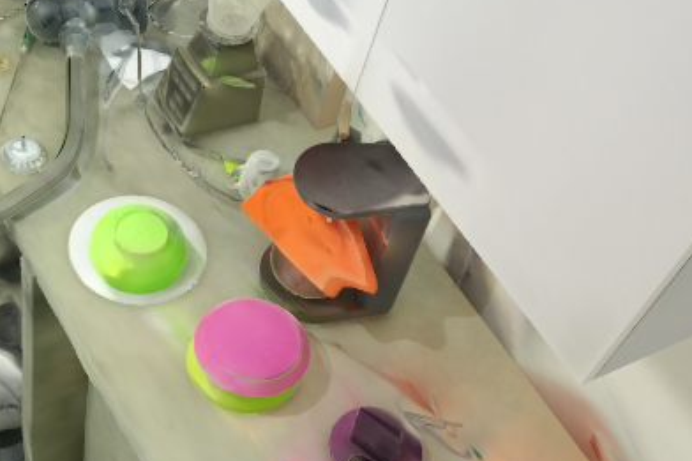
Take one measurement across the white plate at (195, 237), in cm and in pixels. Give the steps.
Real span ≈ 22.6 cm
Opposite edges: (67, 250), (206, 250)
Span in pixels = 206 − 67 = 139 px
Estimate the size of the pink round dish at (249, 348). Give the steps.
Real span ≈ 17.6 cm
Opposite edges: (194, 347), (310, 347)
Span in pixels = 310 − 194 = 116 px
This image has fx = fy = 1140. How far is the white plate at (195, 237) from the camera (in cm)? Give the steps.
Depth = focal length × real span ÷ span in pixels = 1140 × 22.6 ÷ 139 = 185.4 cm
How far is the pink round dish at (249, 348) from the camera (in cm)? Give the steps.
Depth = focal length × real span ÷ span in pixels = 1140 × 17.6 ÷ 116 = 173.0 cm
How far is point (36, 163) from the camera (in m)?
1.91
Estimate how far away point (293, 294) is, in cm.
181.7
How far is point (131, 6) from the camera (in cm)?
201.1
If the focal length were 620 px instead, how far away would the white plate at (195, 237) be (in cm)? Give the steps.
Depth = focal length × real span ÷ span in pixels = 620 × 22.6 ÷ 139 = 100.8 cm
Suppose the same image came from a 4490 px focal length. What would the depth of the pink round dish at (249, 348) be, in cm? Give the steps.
Depth = focal length × real span ÷ span in pixels = 4490 × 17.6 ÷ 116 = 681.2 cm
